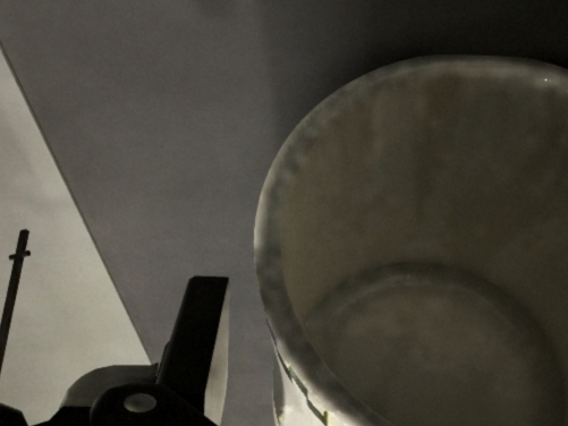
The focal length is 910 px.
How far back from the lens is the spot at pixel <553, 16>?
=> About 16.7 centimeters.
What distance separates the spot at pixel <310, 230> from the camera?
=> Close to 18.6 centimeters.
Who's farther from the camera here, the spot at pixel <396, 422> or the spot at pixel <185, 83>?
=> The farther one is the spot at pixel <396, 422>.
Quick one: depth of the spot at pixel <558, 303>?
=> The depth is 21.3 centimeters.
